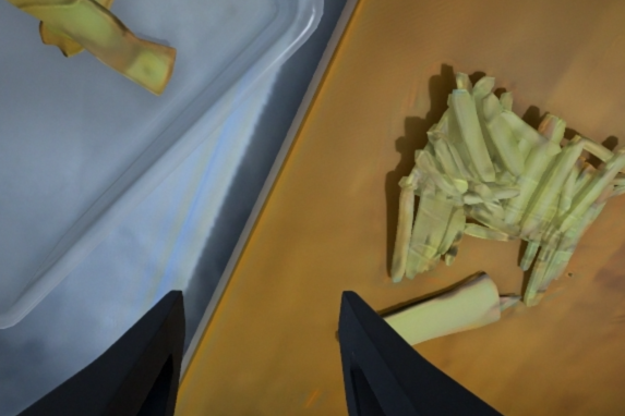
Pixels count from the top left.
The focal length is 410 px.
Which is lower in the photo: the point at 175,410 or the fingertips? The point at 175,410
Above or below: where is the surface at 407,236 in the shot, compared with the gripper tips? Above
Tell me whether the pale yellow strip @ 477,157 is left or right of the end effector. right
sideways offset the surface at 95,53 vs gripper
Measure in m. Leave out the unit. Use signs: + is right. -0.070
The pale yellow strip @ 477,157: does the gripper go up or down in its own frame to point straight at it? up
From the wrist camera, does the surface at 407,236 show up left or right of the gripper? right
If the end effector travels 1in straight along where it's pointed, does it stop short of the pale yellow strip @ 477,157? Yes
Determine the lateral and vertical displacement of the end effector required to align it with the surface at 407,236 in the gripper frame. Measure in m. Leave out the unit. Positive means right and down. (0.063, 0.026)
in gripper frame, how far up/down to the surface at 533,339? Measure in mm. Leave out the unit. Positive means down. 91
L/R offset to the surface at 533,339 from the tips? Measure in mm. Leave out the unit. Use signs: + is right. 137
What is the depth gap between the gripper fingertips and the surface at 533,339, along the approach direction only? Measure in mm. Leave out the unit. 69
